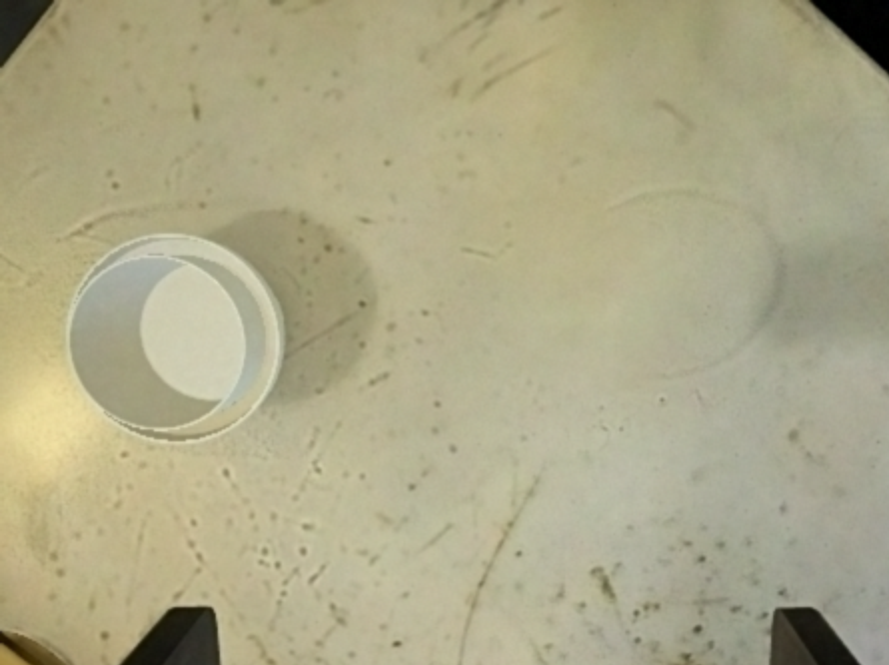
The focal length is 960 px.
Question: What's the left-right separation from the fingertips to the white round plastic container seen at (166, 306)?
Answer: left 13.2 cm

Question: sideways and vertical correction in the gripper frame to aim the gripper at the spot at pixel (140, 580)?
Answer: left 14.8 cm; down 7.7 cm

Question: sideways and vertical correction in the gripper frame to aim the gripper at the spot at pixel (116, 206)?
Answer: left 15.1 cm; up 7.3 cm

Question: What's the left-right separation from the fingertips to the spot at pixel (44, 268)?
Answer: left 18.0 cm

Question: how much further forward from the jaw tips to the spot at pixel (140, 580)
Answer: 21.7 cm

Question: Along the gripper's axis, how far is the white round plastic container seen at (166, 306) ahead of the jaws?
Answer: 22.1 cm

